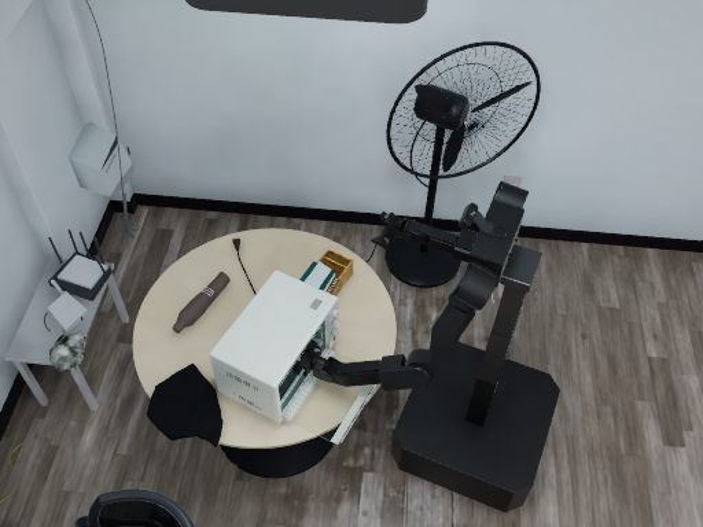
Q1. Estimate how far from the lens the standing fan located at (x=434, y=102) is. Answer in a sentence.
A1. From the lens, the standing fan located at (x=434, y=102) is about 3.12 metres away.

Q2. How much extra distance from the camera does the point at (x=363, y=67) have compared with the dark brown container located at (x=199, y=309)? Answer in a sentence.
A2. Relative to the dark brown container located at (x=199, y=309), the point at (x=363, y=67) is further back by 0.56 metres.

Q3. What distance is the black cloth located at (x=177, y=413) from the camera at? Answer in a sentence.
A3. The distance between the lens and the black cloth located at (x=177, y=413) is 2.62 metres.

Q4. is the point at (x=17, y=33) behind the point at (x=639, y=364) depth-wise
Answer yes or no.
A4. no

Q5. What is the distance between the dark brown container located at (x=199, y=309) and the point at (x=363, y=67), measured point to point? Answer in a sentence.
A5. The real-world distance between the dark brown container located at (x=199, y=309) and the point at (x=363, y=67) is approximately 1.37 metres.

